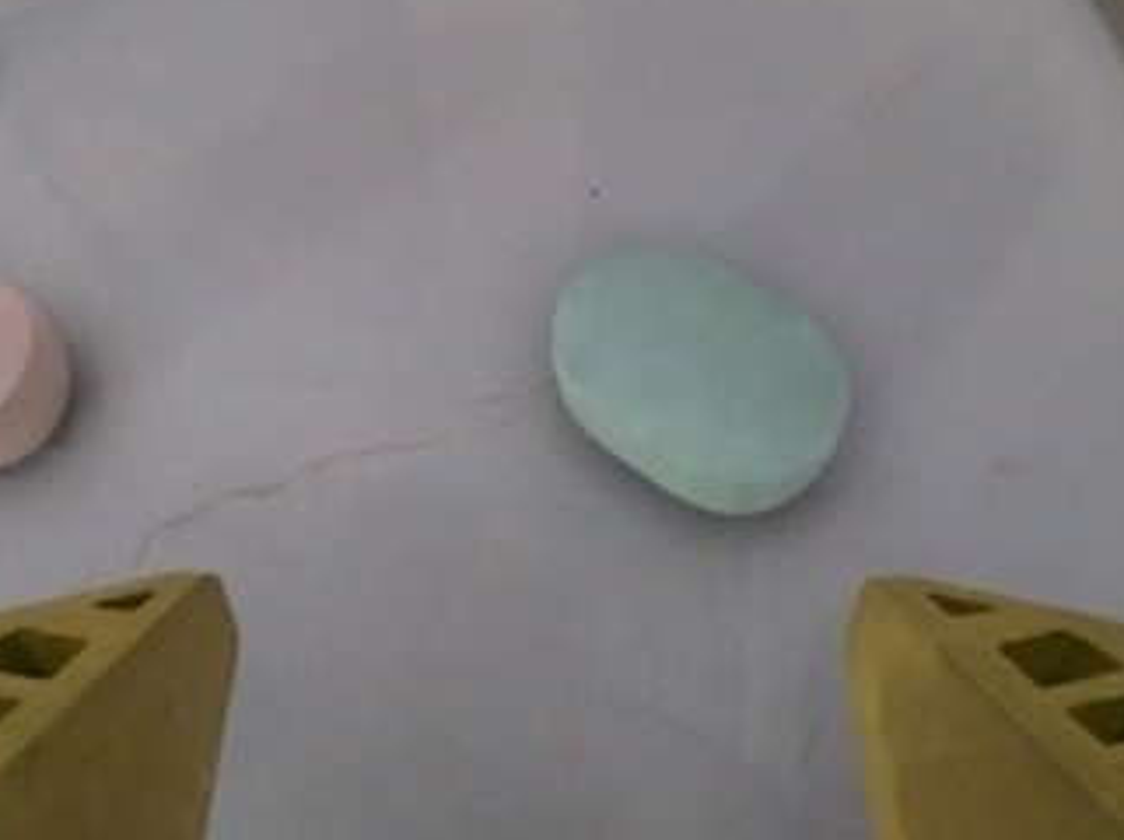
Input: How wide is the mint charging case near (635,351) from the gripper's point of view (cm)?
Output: It measures about 5.9cm.
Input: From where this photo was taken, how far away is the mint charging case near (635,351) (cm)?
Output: Approximately 15.0cm.
